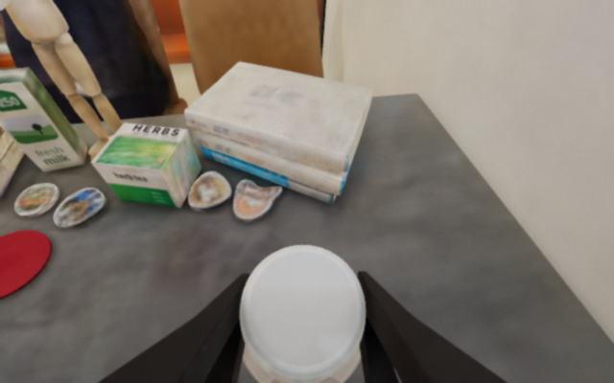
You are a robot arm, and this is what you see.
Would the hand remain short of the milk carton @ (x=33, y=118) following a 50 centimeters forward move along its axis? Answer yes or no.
no
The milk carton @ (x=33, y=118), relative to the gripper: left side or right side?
left
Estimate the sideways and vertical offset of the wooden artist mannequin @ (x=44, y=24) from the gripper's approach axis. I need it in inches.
left 10.3, up 4.3
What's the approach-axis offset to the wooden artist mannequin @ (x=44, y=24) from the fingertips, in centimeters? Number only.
24.2
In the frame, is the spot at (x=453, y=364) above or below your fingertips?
below
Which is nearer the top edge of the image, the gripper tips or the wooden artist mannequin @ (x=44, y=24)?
the wooden artist mannequin @ (x=44, y=24)
